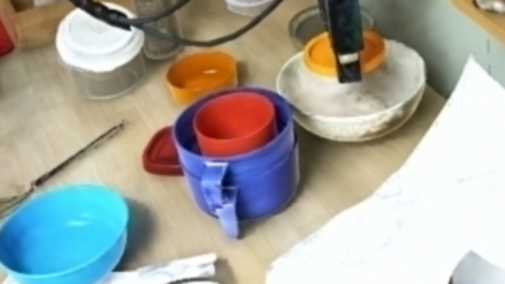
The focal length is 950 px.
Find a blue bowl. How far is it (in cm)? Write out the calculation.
Position in the image: (87, 226)
Opposite edges: (6, 270), (128, 209)
Span in pixels = √((128 - 6)² + (270 - 209)²) = 136 px
True span ≈ 11.4 cm
Depth = focal length · true span / span in pixels = 950 · 11.4 / 136 = 79.6 cm
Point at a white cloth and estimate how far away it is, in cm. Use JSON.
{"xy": [407, 263], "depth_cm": 57.3}
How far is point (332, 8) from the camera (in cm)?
80.3
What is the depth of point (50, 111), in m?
1.054
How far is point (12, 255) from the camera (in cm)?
82.1
